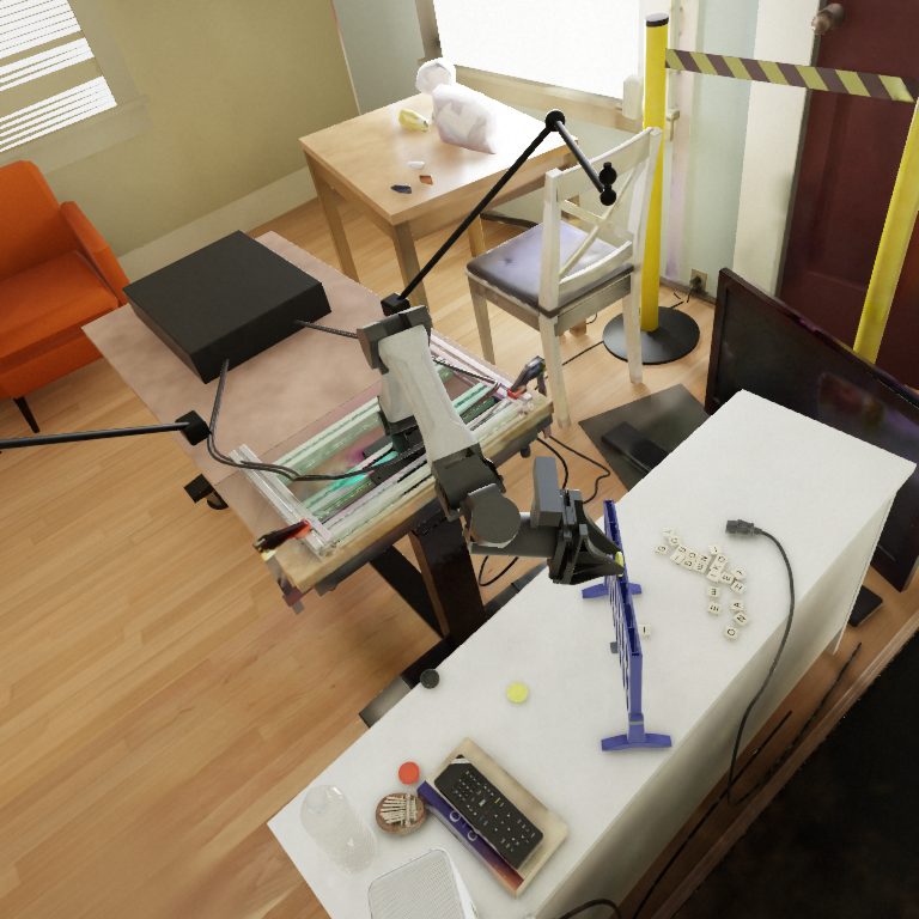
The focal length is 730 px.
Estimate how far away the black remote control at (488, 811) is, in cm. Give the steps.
Physical span ~ 16.1 cm
Edge pixels: (445, 768), (531, 854)
Span in the image = sqrt((531 - 445)**2 + (854 - 768)**2) = 122 px
Distance = focal length * physical span / span in the image = 730 * 16.1 / 122 = 96.3 cm
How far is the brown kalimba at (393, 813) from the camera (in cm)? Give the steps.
Physical span ~ 7.2 cm
Edge pixels: (375, 813), (425, 813)
Span in the image = 425 - 375 = 50 px
Distance = focal length * physical span / span in the image = 730 * 7.2 / 50 = 105.1 cm
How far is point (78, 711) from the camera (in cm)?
199.3
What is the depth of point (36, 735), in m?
1.96
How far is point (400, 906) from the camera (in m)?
0.79
